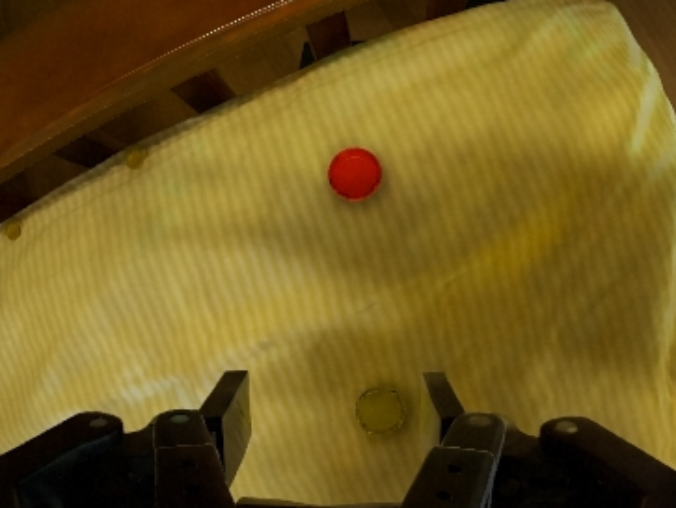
### Check whether the distance from the camera to the yellow chip near column 390, row 414 exceeds 200 mm. Yes or no?
yes

### how about the round game chip near column 351, row 172, is it farther than 700 mm from the camera
Yes or no?
no

### What is the true 3D distance from the yellow chip near column 390, row 414 to the round game chip near column 351, row 172 (mm)? Leave out the unit.
154

### How far from the camera would you say the spot at pixel column 663, row 60 is (mm)? Leave out the unit.
1089

### Please tell me the depth of the spot at pixel column 121, row 499 as seen from the camera. Give it in mm. Leave out the unit.
107

